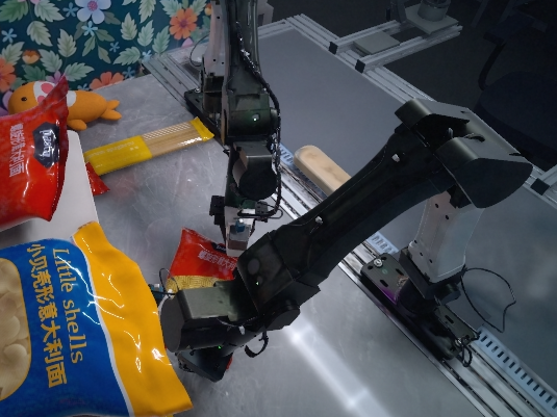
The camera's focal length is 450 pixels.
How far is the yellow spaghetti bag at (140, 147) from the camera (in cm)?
103.4
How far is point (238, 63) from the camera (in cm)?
69.7
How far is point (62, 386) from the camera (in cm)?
30.4
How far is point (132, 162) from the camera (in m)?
0.977
